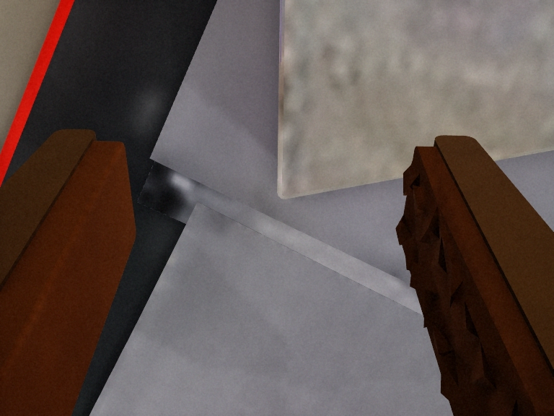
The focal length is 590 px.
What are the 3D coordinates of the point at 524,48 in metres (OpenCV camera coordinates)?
(0.039, -0.025, 0.094)

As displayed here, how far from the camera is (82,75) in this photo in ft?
0.43

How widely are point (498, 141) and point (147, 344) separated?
0.09m

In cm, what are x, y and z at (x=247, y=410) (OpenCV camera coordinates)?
(-0.7, 4.9, 14.2)

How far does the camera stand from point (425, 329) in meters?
0.14

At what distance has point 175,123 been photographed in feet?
0.42

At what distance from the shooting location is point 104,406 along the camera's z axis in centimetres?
14.3

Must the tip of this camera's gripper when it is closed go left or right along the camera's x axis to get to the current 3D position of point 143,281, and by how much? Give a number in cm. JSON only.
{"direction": "left", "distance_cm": 3.0}

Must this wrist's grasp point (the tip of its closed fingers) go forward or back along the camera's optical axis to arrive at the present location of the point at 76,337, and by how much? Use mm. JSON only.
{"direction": "back", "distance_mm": 18}

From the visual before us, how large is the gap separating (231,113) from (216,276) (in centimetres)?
3.7

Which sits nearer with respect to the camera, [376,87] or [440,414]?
[376,87]

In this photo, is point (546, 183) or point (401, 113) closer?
point (401, 113)

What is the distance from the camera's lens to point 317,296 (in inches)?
5.35

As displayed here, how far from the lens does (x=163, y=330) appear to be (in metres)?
0.14

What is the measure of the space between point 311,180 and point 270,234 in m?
0.04

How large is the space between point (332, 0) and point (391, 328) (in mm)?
78

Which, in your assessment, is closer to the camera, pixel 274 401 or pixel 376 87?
pixel 376 87

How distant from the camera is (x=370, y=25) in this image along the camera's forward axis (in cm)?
9.2

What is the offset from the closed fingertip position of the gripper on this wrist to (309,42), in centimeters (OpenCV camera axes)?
(0.6, -2.4, 2.8)

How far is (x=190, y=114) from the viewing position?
129 mm

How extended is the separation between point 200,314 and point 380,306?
1.64 inches

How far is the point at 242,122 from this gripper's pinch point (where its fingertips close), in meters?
0.07

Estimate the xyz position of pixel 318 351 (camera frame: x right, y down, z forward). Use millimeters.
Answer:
(10, 34, 138)

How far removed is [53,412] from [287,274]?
95 millimetres

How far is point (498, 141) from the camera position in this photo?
9.9 cm
